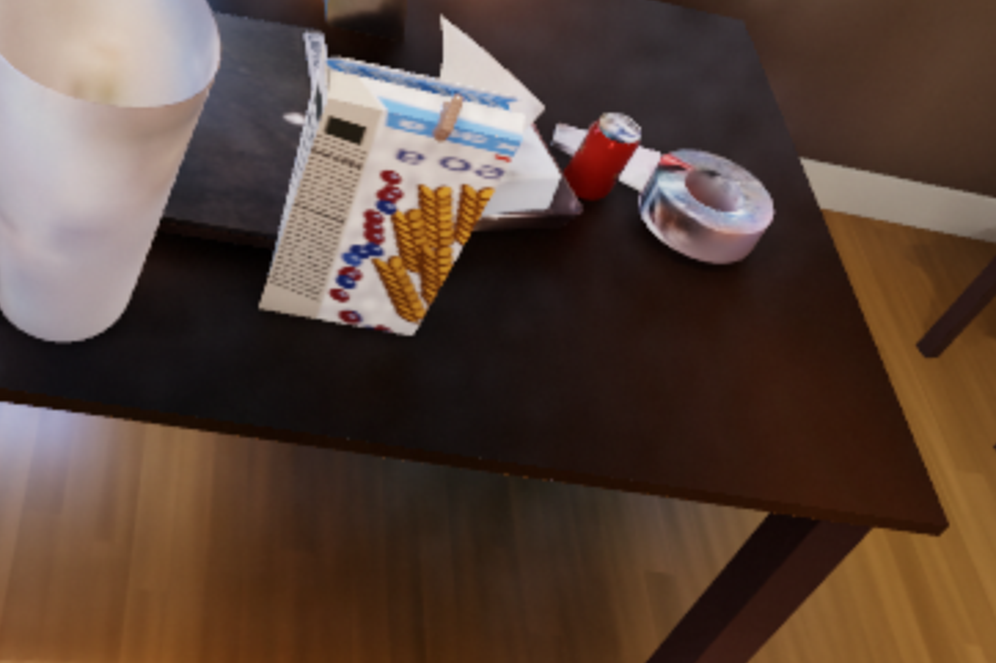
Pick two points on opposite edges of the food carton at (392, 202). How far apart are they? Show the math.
Physical size ≈ 18.2 cm
Endpoints: (291, 178), (475, 222)
Size in the image = √((475 − 291)² + (222 − 178)²) = 189 px
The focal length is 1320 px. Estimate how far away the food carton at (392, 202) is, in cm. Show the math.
Depth = focal length × physical size / size in the image = 1320 × 18.2 / 189 = 127.1 cm
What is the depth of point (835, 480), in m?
1.413
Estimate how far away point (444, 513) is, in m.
2.197
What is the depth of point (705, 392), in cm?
145.6
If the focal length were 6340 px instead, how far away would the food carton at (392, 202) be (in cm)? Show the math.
Depth = focal length × physical size / size in the image = 6340 × 18.2 / 189 = 610.5 cm
